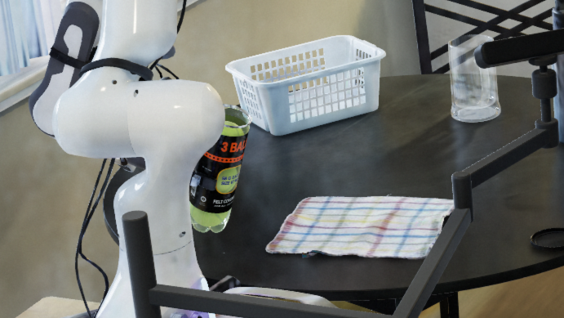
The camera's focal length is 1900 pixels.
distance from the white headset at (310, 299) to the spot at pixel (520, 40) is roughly fifty-three centimetres
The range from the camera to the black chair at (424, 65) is four hundred thirty-seven centimetres.
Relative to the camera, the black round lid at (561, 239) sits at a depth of three hundred ten centimetres.
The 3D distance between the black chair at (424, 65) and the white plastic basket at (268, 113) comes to seventy-eight centimetres.
